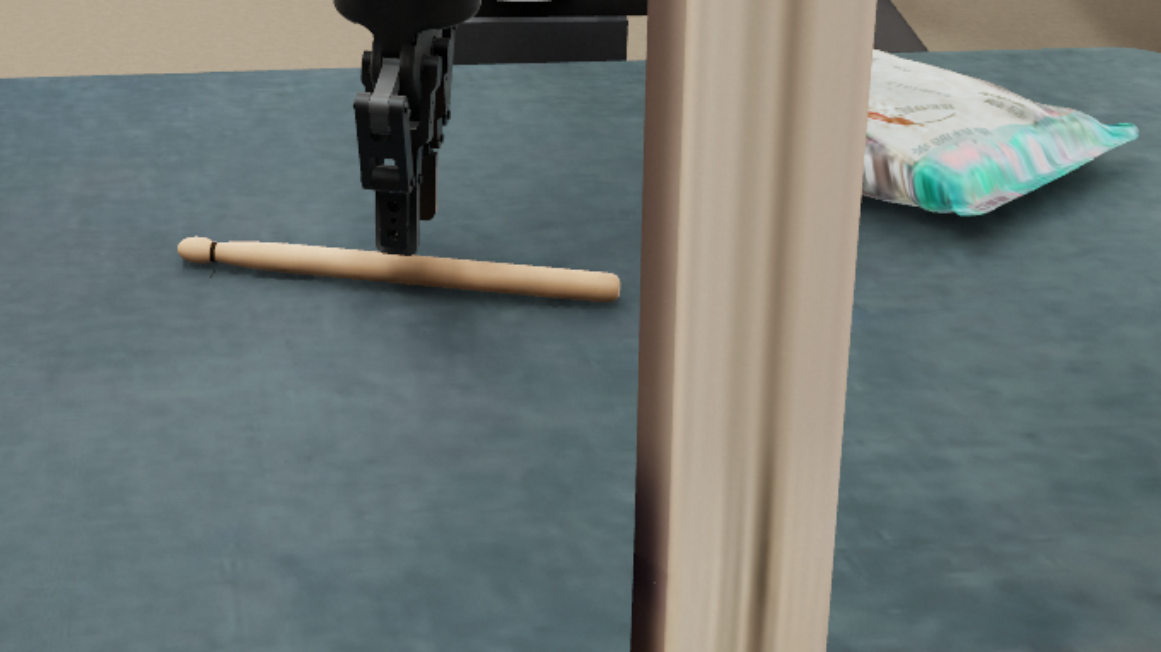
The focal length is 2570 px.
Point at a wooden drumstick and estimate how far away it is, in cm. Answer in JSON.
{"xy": [313, 256], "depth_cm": 136.7}
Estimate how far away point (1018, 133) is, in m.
1.47
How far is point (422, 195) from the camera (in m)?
1.37
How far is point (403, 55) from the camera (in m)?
1.27
